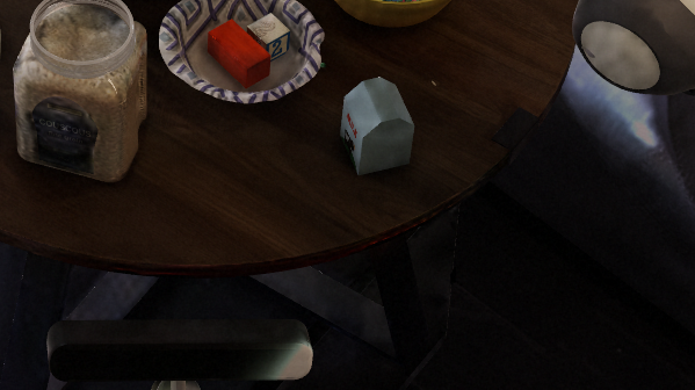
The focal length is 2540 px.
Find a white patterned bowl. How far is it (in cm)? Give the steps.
Position in the image: (287, 77)
Opposite edges: (159, 39), (319, 47)
Size in the image = sqrt((319 - 159)^2 + (47 - 39)^2) = 160 px
True size ≈ 14.9 cm
Distance = focal length * true size / size in the image = 2540 * 14.9 / 160 = 236.5 cm
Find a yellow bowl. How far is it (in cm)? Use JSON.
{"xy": [389, 16], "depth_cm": 240.9}
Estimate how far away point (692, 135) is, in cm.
333.2
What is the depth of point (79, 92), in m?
2.209
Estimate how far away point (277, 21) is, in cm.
240.2
